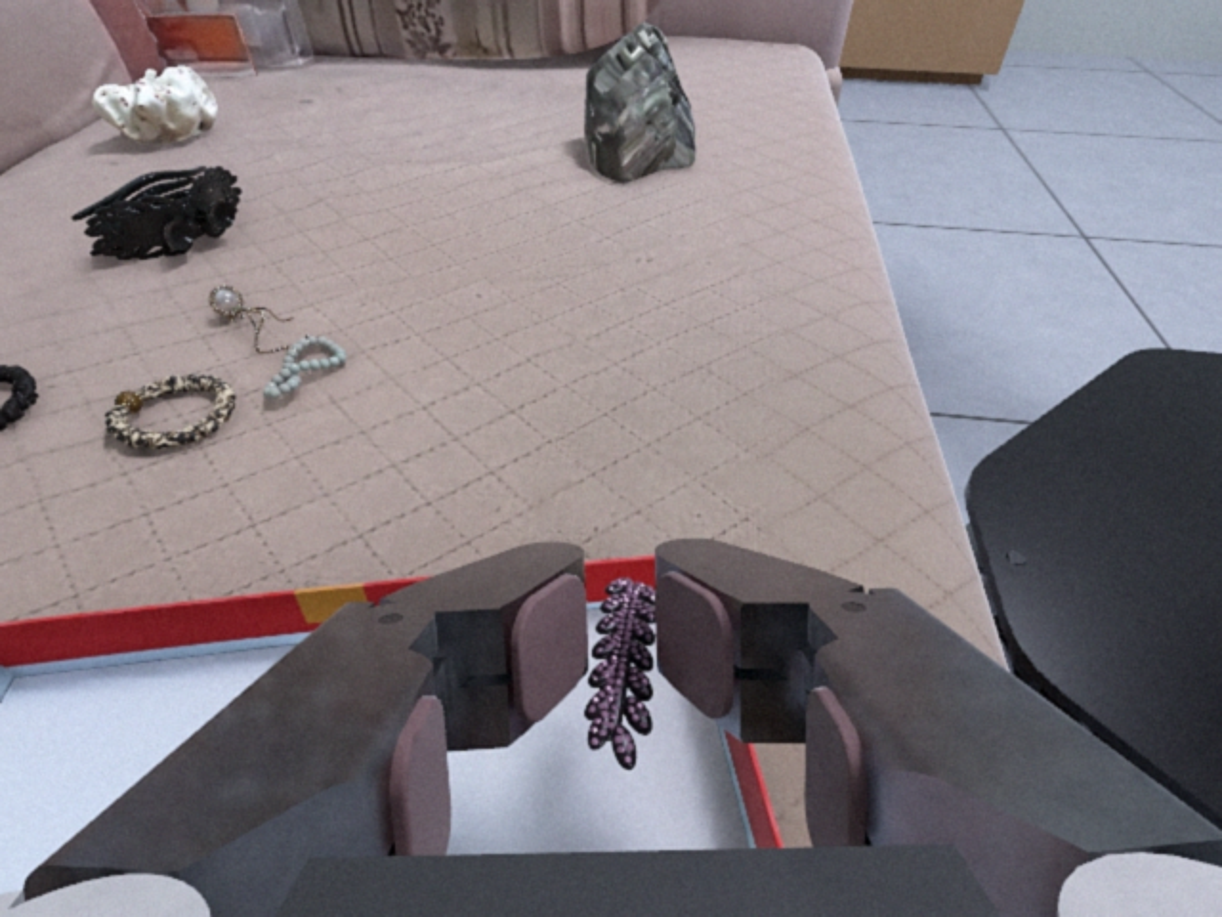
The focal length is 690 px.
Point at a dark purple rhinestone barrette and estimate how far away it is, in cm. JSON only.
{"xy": [602, 709], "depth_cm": 17.6}
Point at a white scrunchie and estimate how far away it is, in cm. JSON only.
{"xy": [136, 107], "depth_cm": 58.7}
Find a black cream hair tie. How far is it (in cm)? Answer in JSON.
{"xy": [195, 383], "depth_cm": 38.4}
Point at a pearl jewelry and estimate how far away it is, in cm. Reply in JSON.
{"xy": [224, 298], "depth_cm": 42.6}
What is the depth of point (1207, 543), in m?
0.494
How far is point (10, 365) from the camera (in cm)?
39.5
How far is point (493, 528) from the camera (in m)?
0.320
